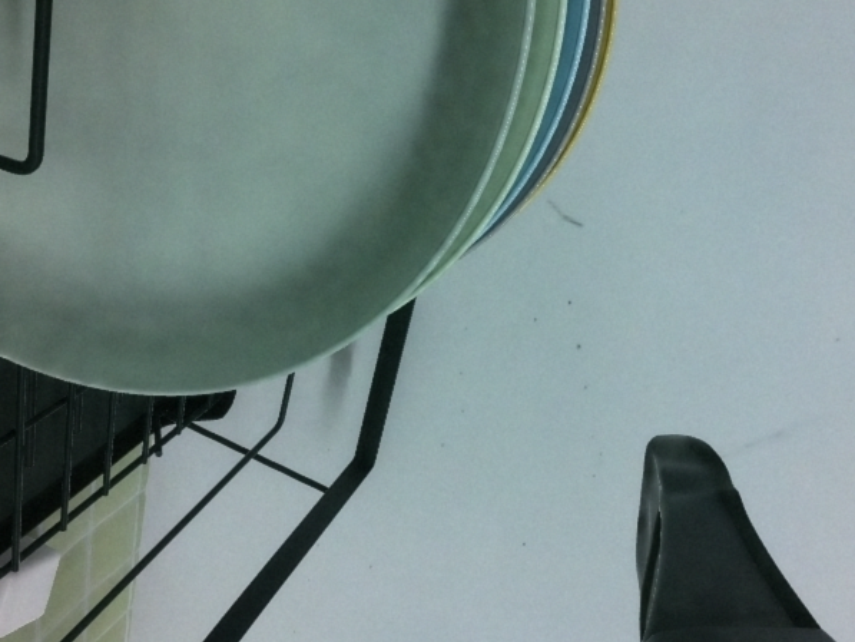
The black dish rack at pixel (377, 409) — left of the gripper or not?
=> yes
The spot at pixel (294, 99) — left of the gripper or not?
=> yes
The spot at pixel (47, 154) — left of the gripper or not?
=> yes
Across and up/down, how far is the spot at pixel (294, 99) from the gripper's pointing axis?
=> In gripper coordinates, pointing the fingers straight at the spot at pixel (294, 99) calls for a shift of 75 millimeters left and 37 millimeters up.
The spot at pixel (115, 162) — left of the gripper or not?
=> yes
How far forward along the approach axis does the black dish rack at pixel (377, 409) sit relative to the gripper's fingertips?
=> It's 320 millimeters.
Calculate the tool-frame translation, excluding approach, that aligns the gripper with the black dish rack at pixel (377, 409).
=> It's 81 millimeters left and 157 millimeters down in the gripper's frame.
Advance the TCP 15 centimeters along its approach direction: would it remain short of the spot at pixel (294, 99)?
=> no
